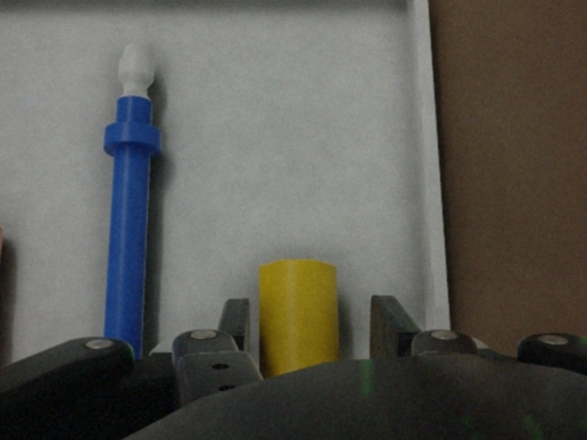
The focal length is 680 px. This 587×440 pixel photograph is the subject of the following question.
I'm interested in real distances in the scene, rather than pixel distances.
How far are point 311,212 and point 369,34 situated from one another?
0.060 metres

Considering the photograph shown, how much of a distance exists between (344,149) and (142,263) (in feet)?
0.220

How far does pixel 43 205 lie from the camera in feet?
0.635

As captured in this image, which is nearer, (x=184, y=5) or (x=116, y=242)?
(x=116, y=242)

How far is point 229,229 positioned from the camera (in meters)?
0.194

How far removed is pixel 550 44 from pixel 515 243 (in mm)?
66

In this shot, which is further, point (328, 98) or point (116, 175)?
point (328, 98)

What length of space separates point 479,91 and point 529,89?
1.6 cm

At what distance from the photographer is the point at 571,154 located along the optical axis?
0.209m

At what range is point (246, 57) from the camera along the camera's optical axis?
0.208 m

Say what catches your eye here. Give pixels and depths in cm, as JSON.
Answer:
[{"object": "long blue rod", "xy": [123, 264], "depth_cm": 17.7}]

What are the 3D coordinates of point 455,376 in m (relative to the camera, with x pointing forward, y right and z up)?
(0.038, 0.009, -0.009)

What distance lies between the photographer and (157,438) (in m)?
0.039

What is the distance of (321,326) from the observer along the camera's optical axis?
0.168 meters

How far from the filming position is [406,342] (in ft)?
0.451

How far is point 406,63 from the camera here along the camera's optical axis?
8.24 inches

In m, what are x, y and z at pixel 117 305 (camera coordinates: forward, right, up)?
(0.175, -0.045, -0.022)
